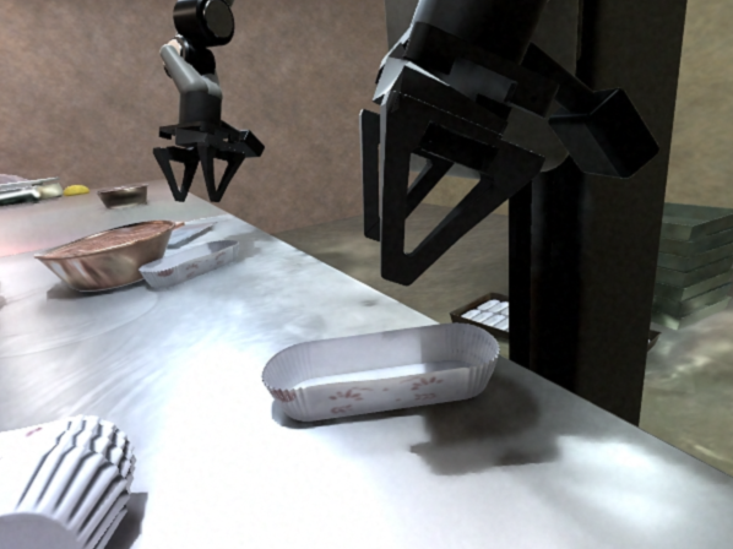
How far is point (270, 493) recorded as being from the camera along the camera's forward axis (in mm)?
213

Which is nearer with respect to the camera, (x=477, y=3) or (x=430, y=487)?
(x=477, y=3)

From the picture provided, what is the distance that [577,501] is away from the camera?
189 millimetres

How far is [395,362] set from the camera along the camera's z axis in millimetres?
310

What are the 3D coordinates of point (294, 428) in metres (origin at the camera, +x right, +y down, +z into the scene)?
(-0.043, 0.093, 0.259)

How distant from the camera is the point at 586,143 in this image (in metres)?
0.23

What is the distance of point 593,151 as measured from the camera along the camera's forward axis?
0.23 meters

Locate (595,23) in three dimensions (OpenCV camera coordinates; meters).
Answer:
(0.182, -0.200, 0.347)

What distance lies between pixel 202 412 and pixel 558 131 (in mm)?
280

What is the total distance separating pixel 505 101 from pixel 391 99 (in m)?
0.05

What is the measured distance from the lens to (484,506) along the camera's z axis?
0.19 m

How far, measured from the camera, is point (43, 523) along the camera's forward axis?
0.16 metres

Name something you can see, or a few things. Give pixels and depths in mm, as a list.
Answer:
- white paper cup (449, 349): 311 mm

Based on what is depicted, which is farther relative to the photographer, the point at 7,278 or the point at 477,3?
the point at 7,278

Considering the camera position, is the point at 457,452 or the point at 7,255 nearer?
the point at 457,452

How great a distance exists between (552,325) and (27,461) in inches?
16.74

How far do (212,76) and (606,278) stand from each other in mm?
577

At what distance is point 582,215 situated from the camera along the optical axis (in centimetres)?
39.6
